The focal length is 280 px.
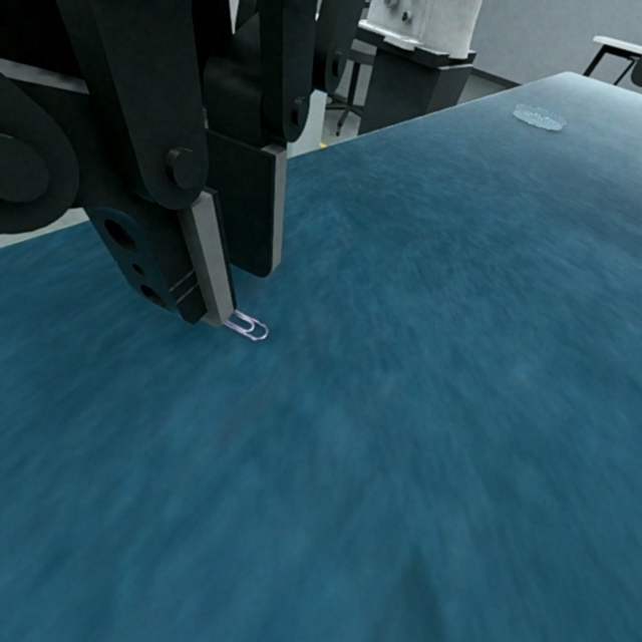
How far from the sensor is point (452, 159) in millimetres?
231

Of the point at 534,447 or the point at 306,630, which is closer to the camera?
the point at 306,630

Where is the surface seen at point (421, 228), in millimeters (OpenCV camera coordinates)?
(59, -54, 161)

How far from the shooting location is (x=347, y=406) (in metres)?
0.09

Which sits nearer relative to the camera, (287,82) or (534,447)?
(287,82)

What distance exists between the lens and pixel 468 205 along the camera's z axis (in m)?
0.19

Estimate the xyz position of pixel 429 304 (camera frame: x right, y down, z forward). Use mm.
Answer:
(49, -7, 125)

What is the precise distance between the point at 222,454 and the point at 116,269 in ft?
0.28

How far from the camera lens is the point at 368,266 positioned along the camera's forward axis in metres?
0.13

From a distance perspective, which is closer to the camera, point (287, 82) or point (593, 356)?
point (287, 82)

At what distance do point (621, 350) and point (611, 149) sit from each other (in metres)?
0.35

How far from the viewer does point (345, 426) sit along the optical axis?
0.09 m

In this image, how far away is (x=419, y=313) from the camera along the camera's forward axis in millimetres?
120

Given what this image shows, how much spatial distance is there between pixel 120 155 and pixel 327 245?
0.11 meters

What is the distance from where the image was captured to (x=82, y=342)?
0.09 m

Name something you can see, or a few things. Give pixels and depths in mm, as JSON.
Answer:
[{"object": "clear round lid", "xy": [543, 121], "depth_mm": 327}]

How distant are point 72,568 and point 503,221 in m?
0.24

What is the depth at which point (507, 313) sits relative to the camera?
129mm
